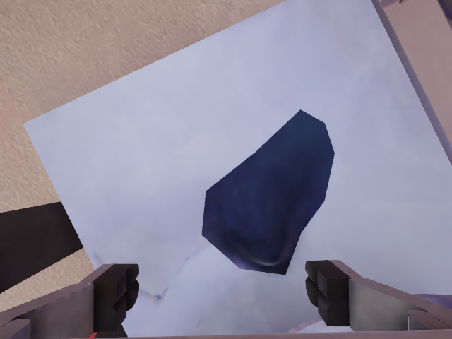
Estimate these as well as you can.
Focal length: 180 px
gripper lateral delta to the dark blue irregular sheet at <296, 180>:
Right by 92 mm.
L/R of the point at <340, 330> w.r.t. gripper:
Right.
side offset from the gripper to the point at <292, 163>:
Right by 89 mm.
fingertip-to-point at <305, 130> distance:
204 mm.
in-hand camera vertical offset from the gripper axis to the point at <340, 330>:
Down by 58 mm.
